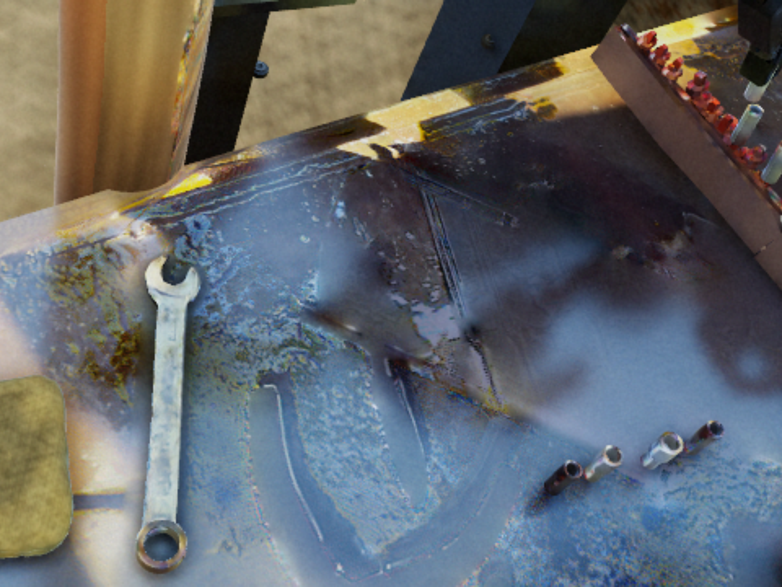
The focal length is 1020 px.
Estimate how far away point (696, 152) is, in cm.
82.2
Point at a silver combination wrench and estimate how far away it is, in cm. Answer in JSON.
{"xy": [170, 408], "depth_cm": 61.9}
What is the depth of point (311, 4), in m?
0.866
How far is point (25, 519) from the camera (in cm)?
55.3
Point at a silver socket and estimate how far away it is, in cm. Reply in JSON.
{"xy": [667, 447], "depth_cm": 66.5}
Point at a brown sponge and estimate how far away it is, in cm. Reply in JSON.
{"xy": [35, 504], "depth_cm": 55.8}
